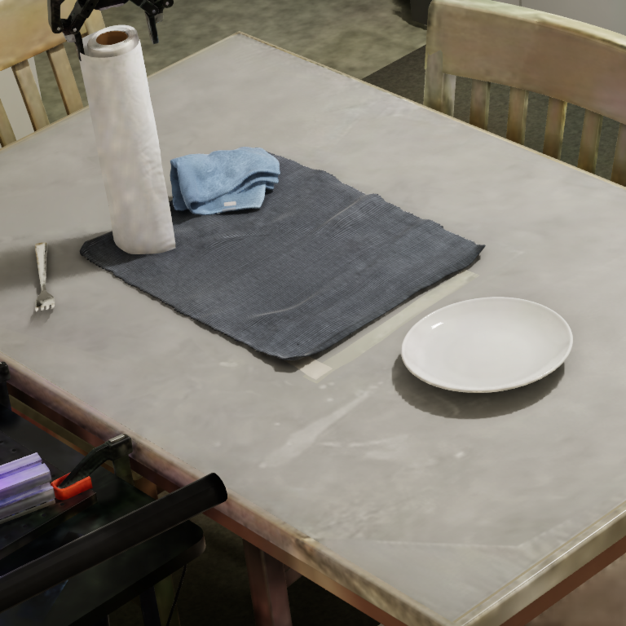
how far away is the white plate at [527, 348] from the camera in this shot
9.2 ft

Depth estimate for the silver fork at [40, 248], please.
10.3 ft

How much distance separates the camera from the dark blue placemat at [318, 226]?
10.2 ft

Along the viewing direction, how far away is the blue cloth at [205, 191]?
10.4 ft

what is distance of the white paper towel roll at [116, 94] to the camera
9.8 ft

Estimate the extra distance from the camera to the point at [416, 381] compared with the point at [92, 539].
1.8 ft

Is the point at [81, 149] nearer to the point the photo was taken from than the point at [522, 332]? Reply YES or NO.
NO

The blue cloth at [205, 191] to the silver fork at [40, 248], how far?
0.7 ft

